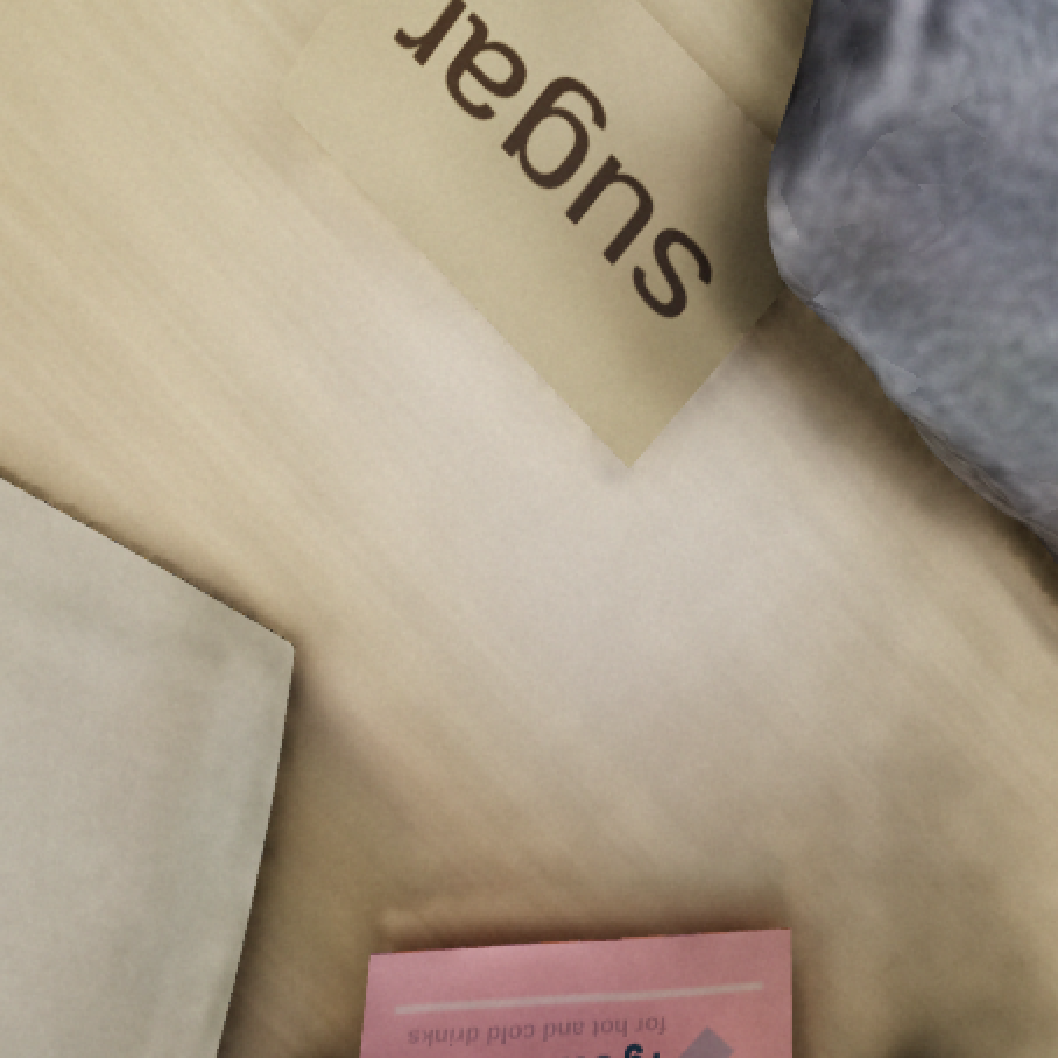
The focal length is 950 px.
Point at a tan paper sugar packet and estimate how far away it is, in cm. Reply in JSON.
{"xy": [492, 166], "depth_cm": 11.4}
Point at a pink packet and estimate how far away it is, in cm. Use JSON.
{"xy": [618, 1028], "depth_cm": 12.1}
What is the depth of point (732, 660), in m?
0.124
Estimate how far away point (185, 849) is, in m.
0.122
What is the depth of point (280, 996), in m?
0.127
